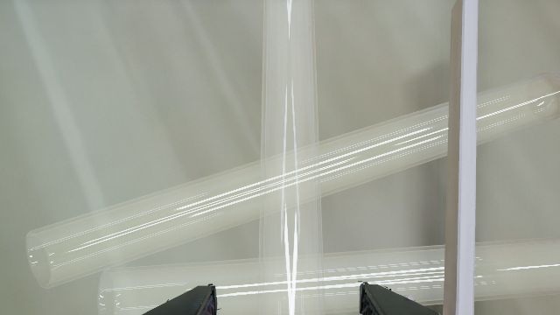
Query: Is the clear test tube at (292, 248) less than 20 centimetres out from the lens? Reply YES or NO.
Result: YES
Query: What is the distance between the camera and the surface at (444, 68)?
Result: approximately 16.7 centimetres
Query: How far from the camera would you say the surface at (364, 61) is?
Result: approximately 16.8 centimetres
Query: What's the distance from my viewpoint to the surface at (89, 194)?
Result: approximately 15.1 centimetres
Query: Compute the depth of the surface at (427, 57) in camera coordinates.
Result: approximately 16.9 centimetres
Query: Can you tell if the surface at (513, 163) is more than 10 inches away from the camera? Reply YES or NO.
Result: NO
